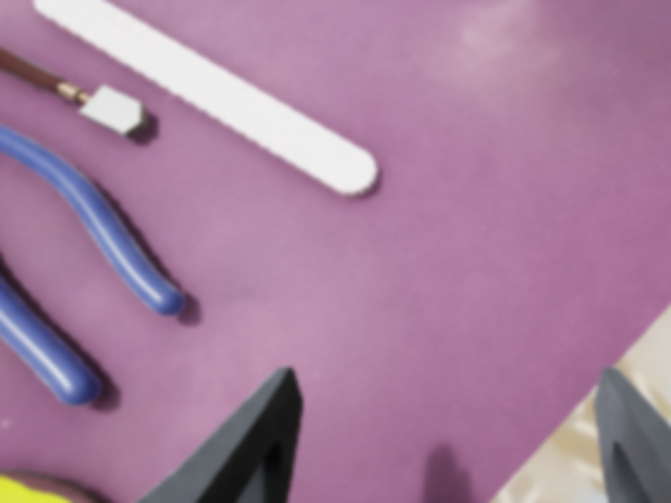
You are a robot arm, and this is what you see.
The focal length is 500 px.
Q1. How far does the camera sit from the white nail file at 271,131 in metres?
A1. 0.213 meters

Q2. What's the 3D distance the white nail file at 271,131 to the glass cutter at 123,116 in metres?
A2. 0.058 meters

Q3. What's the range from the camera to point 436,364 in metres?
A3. 0.175 meters

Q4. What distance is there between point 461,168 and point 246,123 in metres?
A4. 0.089 meters

